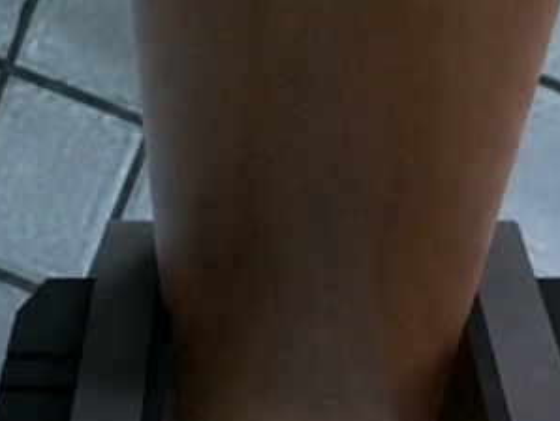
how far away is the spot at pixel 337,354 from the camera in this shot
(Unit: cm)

Estimated at 9.9 centimetres.

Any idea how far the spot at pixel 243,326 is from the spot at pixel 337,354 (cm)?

I'd say 0.7 centimetres.

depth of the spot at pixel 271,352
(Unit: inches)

It's 3.9 inches away.

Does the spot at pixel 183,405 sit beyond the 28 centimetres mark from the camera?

No.

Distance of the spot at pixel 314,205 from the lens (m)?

Looks like 0.082 metres.

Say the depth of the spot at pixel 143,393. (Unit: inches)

The depth is 4.0 inches.

